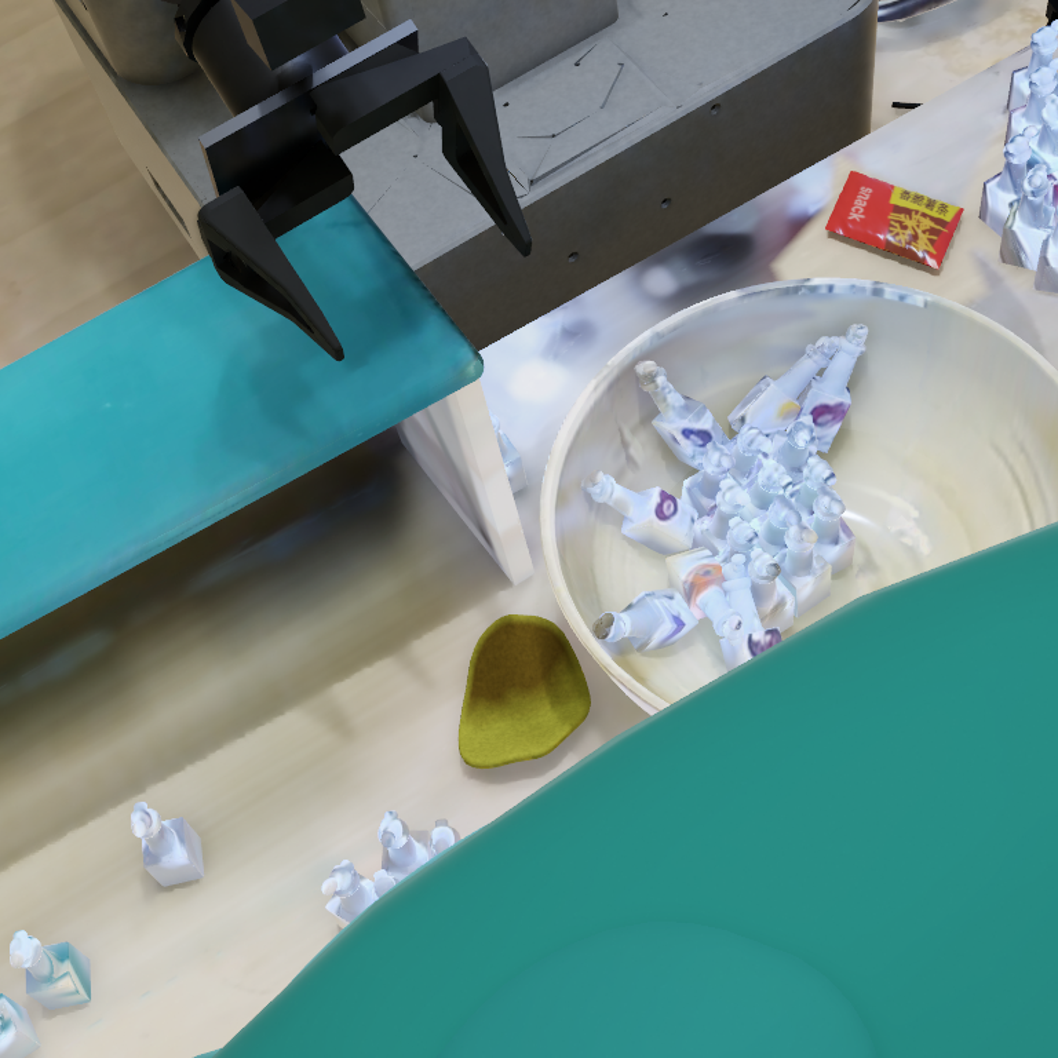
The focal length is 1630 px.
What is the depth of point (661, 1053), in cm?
34.1
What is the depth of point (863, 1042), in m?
0.338
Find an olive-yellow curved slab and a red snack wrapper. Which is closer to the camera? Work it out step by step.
Olive-yellow curved slab: at (535, 711), depth ≈ 90.6 cm
Red snack wrapper: at (922, 233), depth ≈ 101.3 cm
Comparison: 90.6 < 101.3
Answer: olive-yellow curved slab
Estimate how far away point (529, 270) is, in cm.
115.5
